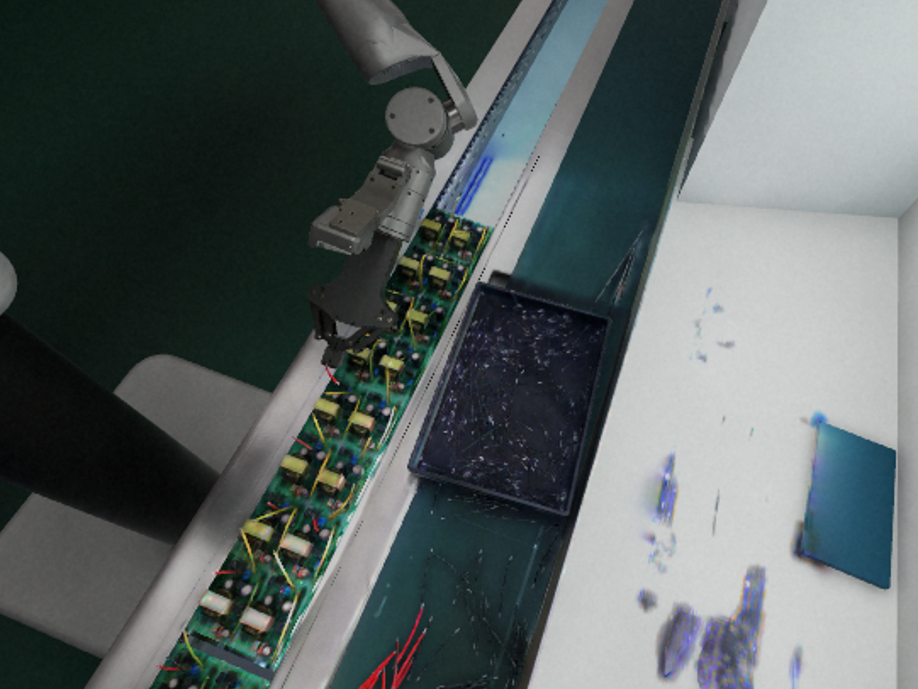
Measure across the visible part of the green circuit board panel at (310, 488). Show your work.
Actual size ≈ 55.3 cm
Endpoints: (229, 651), (455, 200)
Size in pixels = √((455 − 229)² + (651 − 200)²) = 504 px
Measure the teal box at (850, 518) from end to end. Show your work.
Actual size ≈ 17.1 cm
Endpoints: (844, 573), (861, 436)
Size in pixels = √((861 − 844)² + (573 − 436)²) = 138 px
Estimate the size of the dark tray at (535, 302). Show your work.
Actual size ≈ 23.5 cm
Endpoints: (486, 495), (540, 298)
Size in pixels = √((540 − 486)² + (495 − 298)²) = 204 px
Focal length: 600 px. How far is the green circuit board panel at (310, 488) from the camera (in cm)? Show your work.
Depth = focal length × actual size / size in pixels = 600 × 55.3 / 504 = 65.8 cm
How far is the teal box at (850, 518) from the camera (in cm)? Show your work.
Depth = focal length × actual size / size in pixels = 600 × 17.1 / 138 = 74.3 cm
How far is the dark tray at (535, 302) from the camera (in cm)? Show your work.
Depth = focal length × actual size / size in pixels = 600 × 23.5 / 204 = 69.1 cm
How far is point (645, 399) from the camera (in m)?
0.781
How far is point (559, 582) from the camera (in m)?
0.551
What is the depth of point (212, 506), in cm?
59.8
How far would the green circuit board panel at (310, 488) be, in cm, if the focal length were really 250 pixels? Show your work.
Depth = focal length × actual size / size in pixels = 250 × 55.3 / 504 = 27.4 cm
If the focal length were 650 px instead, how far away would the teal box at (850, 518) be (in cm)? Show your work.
Depth = focal length × actual size / size in pixels = 650 × 17.1 / 138 = 80.5 cm
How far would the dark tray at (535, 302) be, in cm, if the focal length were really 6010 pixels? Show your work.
Depth = focal length × actual size / size in pixels = 6010 × 23.5 / 204 = 692.3 cm
